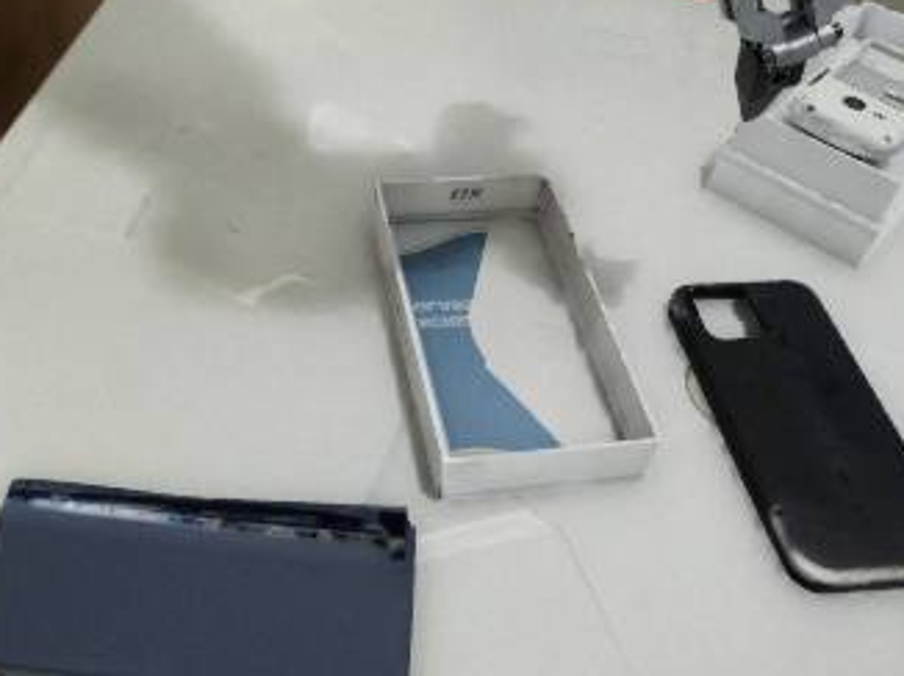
As for the white phone at (x=883, y=123) and the black phone case at (x=847, y=508), the farther away is the white phone.
The longest measurement of the black phone case at (x=847, y=508) is around 16.2 centimeters.
